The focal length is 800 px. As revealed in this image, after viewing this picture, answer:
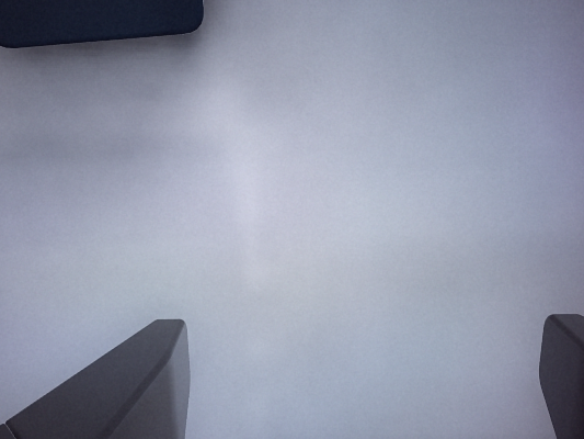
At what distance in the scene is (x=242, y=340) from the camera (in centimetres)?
15.2

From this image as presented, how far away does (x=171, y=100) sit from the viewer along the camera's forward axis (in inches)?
5.27

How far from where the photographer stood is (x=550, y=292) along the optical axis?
0.509ft

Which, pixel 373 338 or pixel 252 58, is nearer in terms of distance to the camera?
pixel 252 58

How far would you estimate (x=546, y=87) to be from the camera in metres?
0.140

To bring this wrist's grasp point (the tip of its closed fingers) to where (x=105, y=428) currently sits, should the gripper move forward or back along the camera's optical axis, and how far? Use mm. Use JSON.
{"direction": "back", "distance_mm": 37}

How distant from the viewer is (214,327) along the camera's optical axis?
0.150 meters

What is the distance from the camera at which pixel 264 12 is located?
13.0 centimetres

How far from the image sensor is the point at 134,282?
0.145 m

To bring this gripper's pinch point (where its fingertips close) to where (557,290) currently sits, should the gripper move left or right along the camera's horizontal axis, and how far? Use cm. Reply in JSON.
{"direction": "right", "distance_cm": 4.1}

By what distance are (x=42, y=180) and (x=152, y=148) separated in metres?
0.020

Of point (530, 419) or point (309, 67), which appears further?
point (530, 419)

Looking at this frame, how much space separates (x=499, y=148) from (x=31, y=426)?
98 millimetres

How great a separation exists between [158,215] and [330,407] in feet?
0.174

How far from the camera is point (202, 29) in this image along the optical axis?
0.427 feet

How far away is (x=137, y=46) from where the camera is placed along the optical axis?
13.0 centimetres

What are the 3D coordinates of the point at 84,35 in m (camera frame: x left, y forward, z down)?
(0.030, 0.116, -0.027)

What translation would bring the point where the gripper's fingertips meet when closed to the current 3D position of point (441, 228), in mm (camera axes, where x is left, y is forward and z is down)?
(-18, 38, -17)

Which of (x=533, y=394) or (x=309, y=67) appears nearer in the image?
(x=309, y=67)

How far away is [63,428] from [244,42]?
7.8cm

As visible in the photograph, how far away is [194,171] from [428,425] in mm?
72

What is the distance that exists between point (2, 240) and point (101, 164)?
23 mm

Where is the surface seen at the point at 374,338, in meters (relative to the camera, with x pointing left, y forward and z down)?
(-0.016, 0.155, 0.023)

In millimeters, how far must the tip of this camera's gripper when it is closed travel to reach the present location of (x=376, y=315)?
44

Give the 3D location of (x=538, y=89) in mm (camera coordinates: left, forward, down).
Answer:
(-43, 140, -23)
